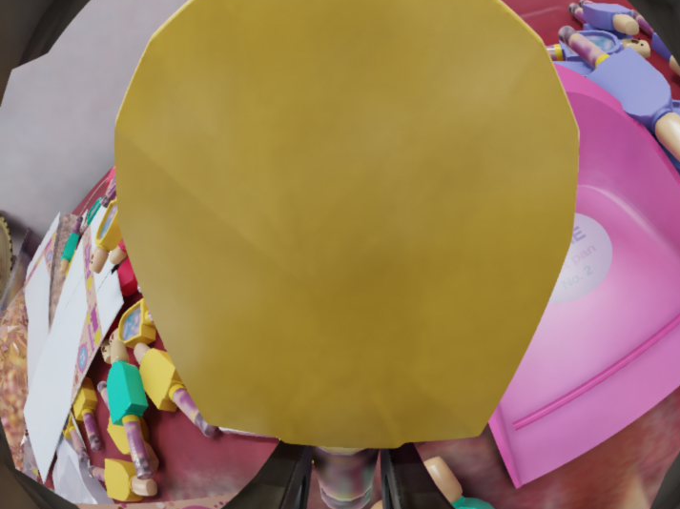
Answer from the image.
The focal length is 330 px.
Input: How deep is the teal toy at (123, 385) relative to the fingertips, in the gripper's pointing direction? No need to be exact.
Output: 14 cm
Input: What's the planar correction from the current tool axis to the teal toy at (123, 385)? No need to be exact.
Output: left 28 cm / down 17 cm
